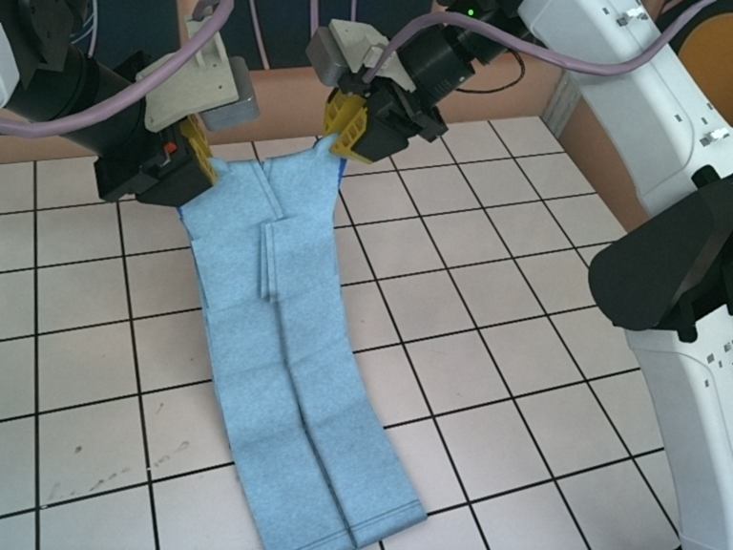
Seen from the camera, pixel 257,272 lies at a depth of 63.1 centimeters.
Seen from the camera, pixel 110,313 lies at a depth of 75.6 centimeters.
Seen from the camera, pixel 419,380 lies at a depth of 75.2 centimeters.
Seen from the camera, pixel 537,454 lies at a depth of 71.0 centimeters.
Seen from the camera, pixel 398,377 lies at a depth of 75.1 centimeters.
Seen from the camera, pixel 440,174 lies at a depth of 99.8 centimeters.
